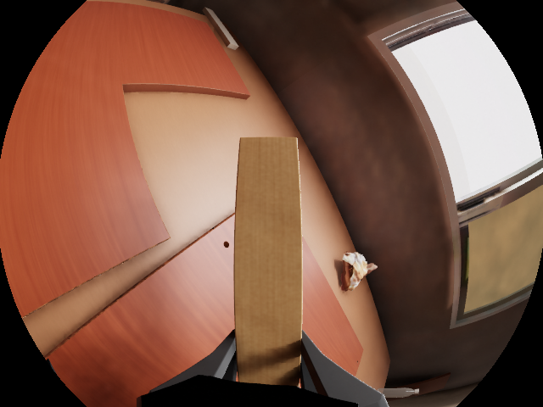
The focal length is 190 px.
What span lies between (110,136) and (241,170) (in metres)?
0.163

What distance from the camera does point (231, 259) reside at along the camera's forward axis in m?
0.214

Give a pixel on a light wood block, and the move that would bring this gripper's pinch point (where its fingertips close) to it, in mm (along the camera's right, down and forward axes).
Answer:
(260, 200), offset (-4, -89, 6)

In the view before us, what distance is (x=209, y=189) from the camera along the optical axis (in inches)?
9.65

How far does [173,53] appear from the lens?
0.776 feet

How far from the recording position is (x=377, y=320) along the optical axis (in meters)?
0.591

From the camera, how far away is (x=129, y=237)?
0.137 m

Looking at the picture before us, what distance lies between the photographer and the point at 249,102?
1.303ft

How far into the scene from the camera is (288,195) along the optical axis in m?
0.110

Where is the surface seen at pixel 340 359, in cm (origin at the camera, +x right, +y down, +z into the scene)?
(15.5, 34.9, 30.4)

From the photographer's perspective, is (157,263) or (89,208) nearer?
(89,208)

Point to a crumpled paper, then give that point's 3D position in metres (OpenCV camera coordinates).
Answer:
(351, 277), at (0.198, 0.183, 0.414)

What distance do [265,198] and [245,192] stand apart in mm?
13

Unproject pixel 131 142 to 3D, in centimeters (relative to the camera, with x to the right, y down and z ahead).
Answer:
(-15.3, -6.7, 16.0)

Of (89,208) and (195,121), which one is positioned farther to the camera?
(195,121)

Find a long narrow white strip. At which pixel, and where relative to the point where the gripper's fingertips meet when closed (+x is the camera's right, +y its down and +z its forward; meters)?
[207, 12], offset (-0.225, -0.767, 0.293)

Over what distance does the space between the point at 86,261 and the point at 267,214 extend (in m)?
0.158

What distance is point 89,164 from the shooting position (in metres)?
0.119

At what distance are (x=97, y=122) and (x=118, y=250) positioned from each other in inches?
5.50

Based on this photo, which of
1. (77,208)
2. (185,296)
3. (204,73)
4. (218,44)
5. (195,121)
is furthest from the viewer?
(218,44)
